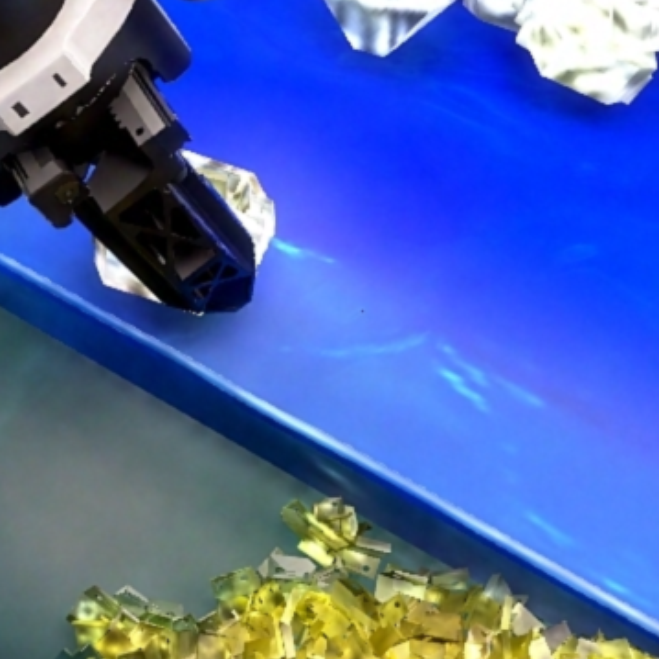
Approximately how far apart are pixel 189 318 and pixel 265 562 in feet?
0.257

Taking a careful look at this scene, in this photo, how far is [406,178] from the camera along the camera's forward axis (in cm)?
55.5

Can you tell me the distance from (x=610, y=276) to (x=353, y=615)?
0.443 ft

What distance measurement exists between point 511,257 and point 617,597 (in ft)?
0.398

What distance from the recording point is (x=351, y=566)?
1.609ft

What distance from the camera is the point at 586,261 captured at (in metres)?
0.536

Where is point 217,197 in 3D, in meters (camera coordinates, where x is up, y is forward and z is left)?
(0.033, 0.449, 0.028)

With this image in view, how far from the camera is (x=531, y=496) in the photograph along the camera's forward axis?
0.476 meters

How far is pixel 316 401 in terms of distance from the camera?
49.3 centimetres

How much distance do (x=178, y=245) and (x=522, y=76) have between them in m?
0.182

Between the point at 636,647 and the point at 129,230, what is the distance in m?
0.173

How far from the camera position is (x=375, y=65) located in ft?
1.937

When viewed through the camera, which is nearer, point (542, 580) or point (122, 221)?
point (122, 221)

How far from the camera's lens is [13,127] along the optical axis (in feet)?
1.324

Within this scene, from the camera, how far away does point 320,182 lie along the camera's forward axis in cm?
55.1

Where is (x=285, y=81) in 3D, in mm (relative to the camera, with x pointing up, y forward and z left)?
(80, 582, 14)

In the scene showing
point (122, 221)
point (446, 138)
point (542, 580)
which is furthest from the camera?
point (446, 138)

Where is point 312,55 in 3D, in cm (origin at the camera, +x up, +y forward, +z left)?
(8.9, 59.1, 0.5)

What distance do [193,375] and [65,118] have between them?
108 millimetres

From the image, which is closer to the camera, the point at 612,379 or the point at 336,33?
the point at 612,379

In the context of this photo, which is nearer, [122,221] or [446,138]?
[122,221]

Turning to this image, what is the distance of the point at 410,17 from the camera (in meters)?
0.547

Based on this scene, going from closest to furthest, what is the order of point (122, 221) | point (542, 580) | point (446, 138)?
1. point (122, 221)
2. point (542, 580)
3. point (446, 138)
